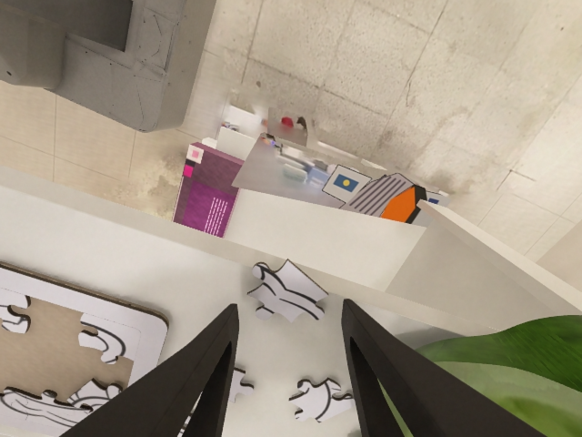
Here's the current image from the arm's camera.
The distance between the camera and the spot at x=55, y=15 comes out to 47.3cm.
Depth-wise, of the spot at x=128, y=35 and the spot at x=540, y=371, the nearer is the spot at x=540, y=371.
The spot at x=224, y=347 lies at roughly 8.7cm from the camera.
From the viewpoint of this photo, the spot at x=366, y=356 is 7.8cm away.
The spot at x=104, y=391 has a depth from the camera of 14.0cm.
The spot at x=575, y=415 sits 8.3cm from the camera.
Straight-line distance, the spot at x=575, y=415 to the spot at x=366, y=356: 7.5cm.
